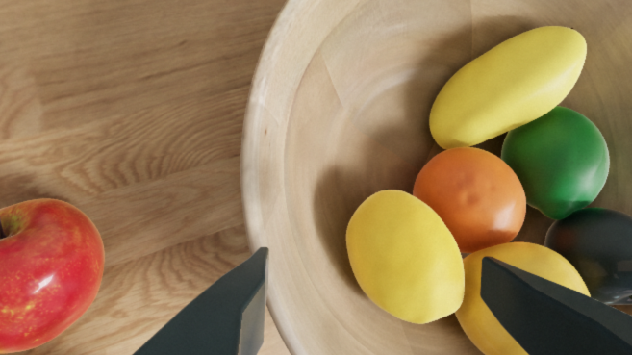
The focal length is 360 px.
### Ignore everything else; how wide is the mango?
About 0.060 m.

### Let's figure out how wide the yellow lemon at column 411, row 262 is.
0.064 m wide.

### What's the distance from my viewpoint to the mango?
Somewhere near 0.246 m.

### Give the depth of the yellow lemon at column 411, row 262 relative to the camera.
It's about 0.199 m away.

